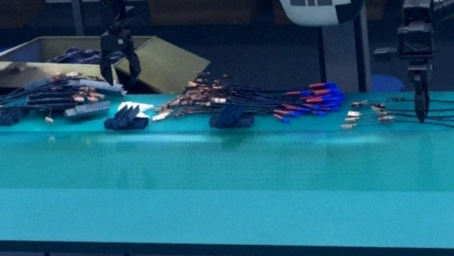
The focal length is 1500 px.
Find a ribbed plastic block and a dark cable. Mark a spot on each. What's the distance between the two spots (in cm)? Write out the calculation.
Ribbed plastic block: at (68, 113), depth ≈ 465.7 cm
Dark cable: at (342, 126), depth ≈ 439.3 cm
Gap across the image ≈ 84.5 cm
Depth gap = 465.7 - 439.3 = 26.4 cm
Distance = √(gap across the image² + depth gap²) = √(84.5² + 26.4²) = 88.5 cm
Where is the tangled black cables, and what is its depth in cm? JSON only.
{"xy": [196, 98], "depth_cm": 466.3}
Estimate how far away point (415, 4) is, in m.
4.226
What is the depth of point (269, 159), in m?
4.221
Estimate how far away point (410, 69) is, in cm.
424.9
